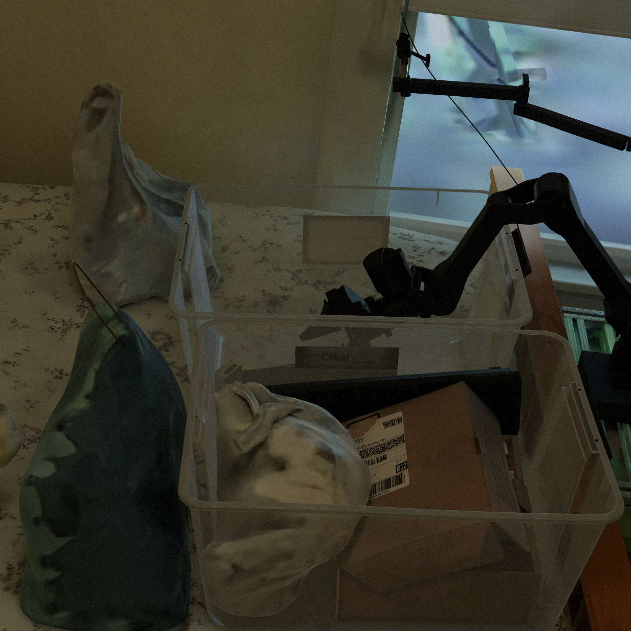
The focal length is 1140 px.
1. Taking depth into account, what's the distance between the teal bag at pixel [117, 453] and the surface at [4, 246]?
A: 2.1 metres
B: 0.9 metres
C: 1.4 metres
B
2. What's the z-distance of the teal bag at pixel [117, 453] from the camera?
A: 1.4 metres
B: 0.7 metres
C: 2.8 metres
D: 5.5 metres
A
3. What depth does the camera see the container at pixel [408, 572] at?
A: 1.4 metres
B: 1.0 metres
A
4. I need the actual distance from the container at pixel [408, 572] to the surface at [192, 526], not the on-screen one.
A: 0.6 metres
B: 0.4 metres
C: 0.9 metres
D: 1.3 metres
B
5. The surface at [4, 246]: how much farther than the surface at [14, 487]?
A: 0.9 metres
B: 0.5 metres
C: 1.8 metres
B
